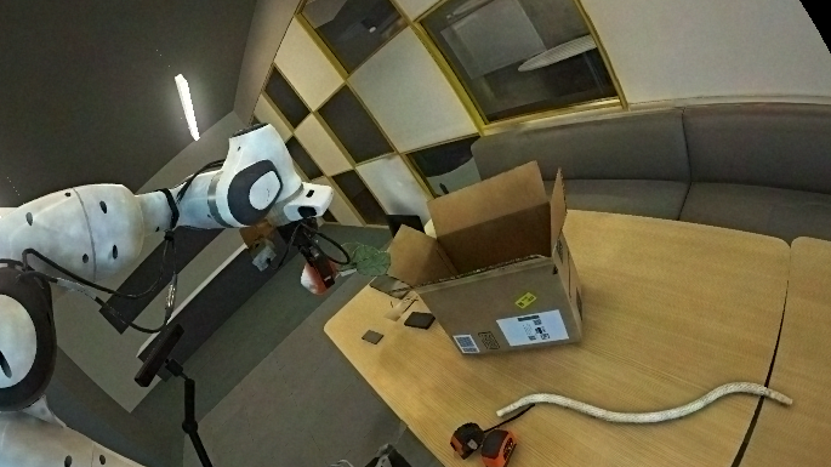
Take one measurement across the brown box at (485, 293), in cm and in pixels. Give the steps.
Actual span ≈ 43.0 cm
Edges: (467, 186), (496, 352)
Span in pixels = √((496 − 467)² + (352 − 186)²) = 169 px
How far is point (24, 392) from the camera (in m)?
0.15
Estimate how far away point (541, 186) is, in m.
0.73
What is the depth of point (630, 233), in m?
0.83
